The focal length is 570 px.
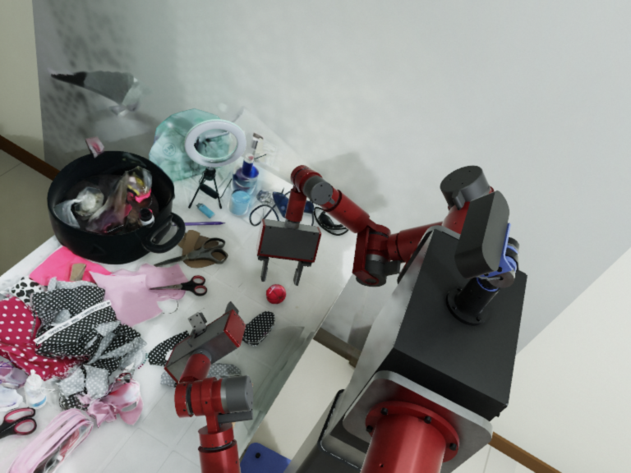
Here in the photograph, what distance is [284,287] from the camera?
1562mm

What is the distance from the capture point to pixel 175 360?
107.7 cm

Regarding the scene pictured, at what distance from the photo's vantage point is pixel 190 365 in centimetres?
100.9

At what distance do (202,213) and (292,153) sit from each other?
0.37 metres

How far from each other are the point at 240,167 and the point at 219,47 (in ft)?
1.21

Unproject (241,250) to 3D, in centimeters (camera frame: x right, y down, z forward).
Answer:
(-20.5, 4.0, 160.4)

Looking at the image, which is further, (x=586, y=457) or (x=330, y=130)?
(x=586, y=457)

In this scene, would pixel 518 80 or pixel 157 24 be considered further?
pixel 157 24

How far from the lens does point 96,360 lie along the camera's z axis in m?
1.26

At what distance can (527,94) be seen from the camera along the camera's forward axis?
1402 millimetres

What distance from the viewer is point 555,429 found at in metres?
2.06

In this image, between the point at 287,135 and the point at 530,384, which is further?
the point at 530,384

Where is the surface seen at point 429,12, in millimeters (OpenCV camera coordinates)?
(275, -541, 1388)

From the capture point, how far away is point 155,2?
5.654ft

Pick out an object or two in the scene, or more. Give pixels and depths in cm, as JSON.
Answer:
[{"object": "ring light", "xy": [192, 151], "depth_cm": 151.1}, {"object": "glue bottle", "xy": [34, 401], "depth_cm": 114.9}, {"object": "scrap", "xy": [73, 383], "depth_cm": 121.3}]

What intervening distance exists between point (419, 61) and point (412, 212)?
478 millimetres

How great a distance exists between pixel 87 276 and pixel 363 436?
81.9 cm

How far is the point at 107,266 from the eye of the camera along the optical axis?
1.45 metres
